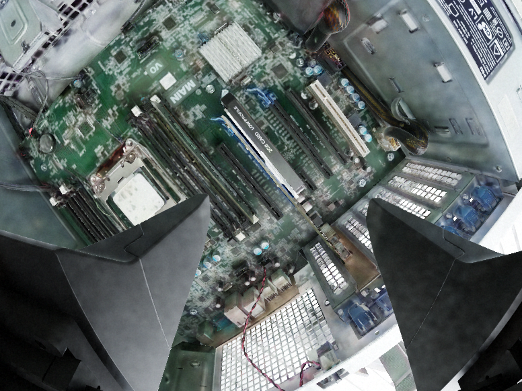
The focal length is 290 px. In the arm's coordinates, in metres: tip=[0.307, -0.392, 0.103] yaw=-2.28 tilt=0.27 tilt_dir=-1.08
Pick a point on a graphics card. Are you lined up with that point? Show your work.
Graphics card: at (288, 175)
Going straight down, the gripper lands at: (268, 173)
Gap right in the picture ≈ 0.014 m
Gap up in the picture ≈ -0.001 m
Picture right, in the arm's axes = (cos(yaw), sin(yaw)) = (cos(-2.28), sin(-2.28)) = (-0.651, -0.759)
Picture up, in the arm's axes = (-sin(yaw), cos(yaw)) = (0.759, -0.651)
Move = gap right · picture right + gap up · picture up = 0.014 · (-0.651, -0.759) + (-0.001) · (0.759, -0.651) = (-0.010, -0.010) m
Goal = tip + move = (0.307, -0.392) + (-0.010, -0.010) = (0.297, -0.402) m
Length of the move = √((-0.010)² + (-0.010)²) = 0.014 m
Lined up (within 0.02 m)? 0.014 < 0.02, so yes
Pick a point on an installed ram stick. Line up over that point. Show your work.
Installed ram stick: at (168, 117)
Going straight down, the gripper lands at: (268, 173)
Gap right in the picture ≈ -0.083 m
Gap up in the picture ≈ 0.040 m
Picture right, in the arm's axes = (cos(yaw), sin(yaw)) = (cos(-2.28), sin(-2.28)) = (-0.651, -0.759)
Picture up, in the arm's axes = (-sin(yaw), cos(yaw)) = (0.759, -0.651)
Move = gap right · picture right + gap up · picture up = -0.083 · (-0.651, -0.759) + 0.040 · (0.759, -0.651) = (0.084, 0.037) m
Goal = tip + move = (0.307, -0.392) + (0.084, 0.037) = (0.391, -0.355) m
Length of the move = √(0.084² + 0.037²) = 0.092 m
Lined up before the move (within 0.02 m)? 0.092 ≥ 0.02, so no
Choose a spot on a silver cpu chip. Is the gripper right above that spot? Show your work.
Silver cpu chip: at (144, 200)
Going straight down, the gripper lands at: (268, 173)
Gap right in the picture ≈ -0.110 m
Gap up in the picture ≈ -0.038 m
Picture right, in the arm's axes = (cos(yaw), sin(yaw)) = (cos(-2.28), sin(-2.28)) = (-0.651, -0.759)
Picture up, in the arm's axes = (-sin(yaw), cos(yaw)) = (0.759, -0.651)
Move = gap right · picture right + gap up · picture up = -0.110 · (-0.651, -0.759) + (-0.038) · (0.759, -0.651) = (0.043, 0.108) m
Goal = tip + move = (0.307, -0.392) + (0.043, 0.108) = (0.350, -0.284) m
Length of the move = √(0.043² + 0.108²) = 0.116 m
Lined up (within 0.02 m)? 0.116 ≥ 0.02, so no
